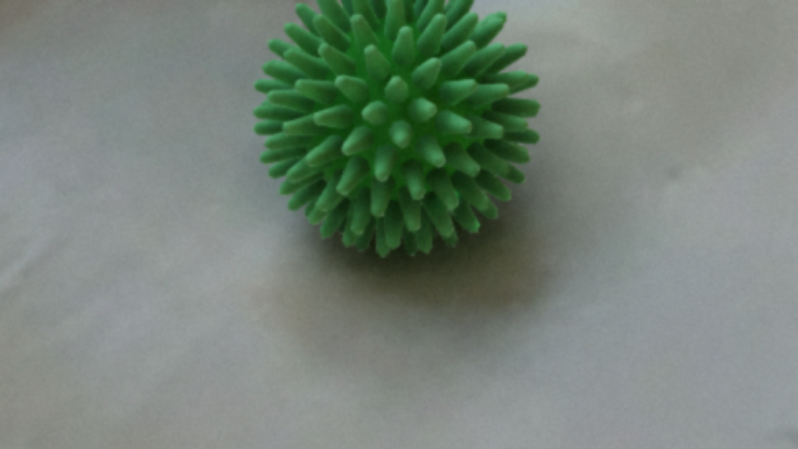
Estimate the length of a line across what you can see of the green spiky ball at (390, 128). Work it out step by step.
Physical span ≈ 4.2 cm
Opposite edges: (252, 128), (532, 128)
Apparent span = 532 - 252 = 280 px
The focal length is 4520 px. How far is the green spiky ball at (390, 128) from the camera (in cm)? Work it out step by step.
Depth = focal length · physical span / apparent span = 4520 · 4.2 / 280 = 67.8 cm
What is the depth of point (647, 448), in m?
0.63
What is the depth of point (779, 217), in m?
0.66
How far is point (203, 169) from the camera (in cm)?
67.6
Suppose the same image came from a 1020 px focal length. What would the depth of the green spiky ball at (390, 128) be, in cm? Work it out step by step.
Depth = focal length · physical span / apparent span = 1020 · 4.2 / 280 = 15.3 cm
